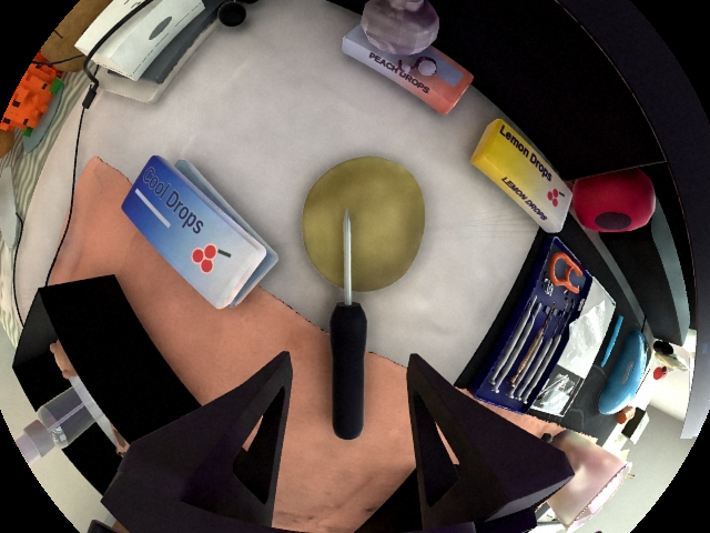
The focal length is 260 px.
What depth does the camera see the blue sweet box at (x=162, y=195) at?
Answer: 10.6 cm
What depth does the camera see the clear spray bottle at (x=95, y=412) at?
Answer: 9.6 cm
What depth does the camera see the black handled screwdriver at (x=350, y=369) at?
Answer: 13.5 cm
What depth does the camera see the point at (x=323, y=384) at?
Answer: 15.5 cm
